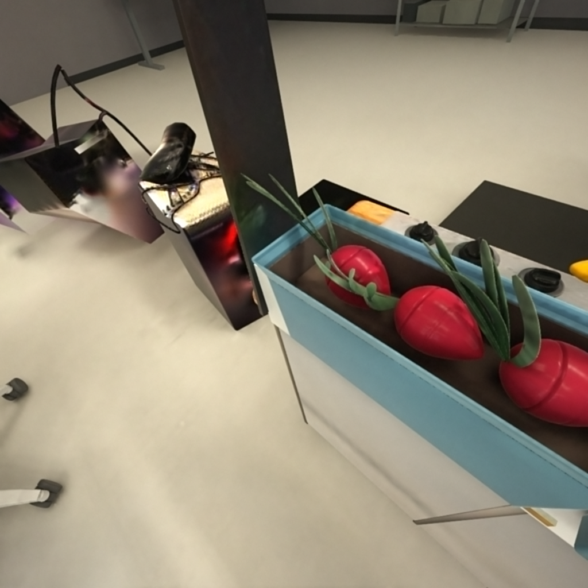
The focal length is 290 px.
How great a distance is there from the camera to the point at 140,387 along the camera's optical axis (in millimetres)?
999

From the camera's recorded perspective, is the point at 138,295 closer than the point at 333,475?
No

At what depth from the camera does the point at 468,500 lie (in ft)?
1.215

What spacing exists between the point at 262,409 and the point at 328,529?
0.340 metres

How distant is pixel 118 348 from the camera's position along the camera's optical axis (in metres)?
1.110

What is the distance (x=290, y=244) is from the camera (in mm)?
263

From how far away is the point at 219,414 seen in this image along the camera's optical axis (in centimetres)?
91.0

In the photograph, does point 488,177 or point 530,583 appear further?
point 488,177

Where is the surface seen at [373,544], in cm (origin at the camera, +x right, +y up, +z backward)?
(18.4, -57.9, -68.1)

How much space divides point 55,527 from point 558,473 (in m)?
1.118

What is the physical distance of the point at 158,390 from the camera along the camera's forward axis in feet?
3.229

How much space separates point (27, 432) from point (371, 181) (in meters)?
1.784

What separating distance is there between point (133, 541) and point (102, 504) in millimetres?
139

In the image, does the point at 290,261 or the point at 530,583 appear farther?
the point at 530,583

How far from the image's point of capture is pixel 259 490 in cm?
77.4

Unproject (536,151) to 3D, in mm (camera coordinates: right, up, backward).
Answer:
(1309, 770, -1589)

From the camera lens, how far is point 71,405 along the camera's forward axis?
0.990m
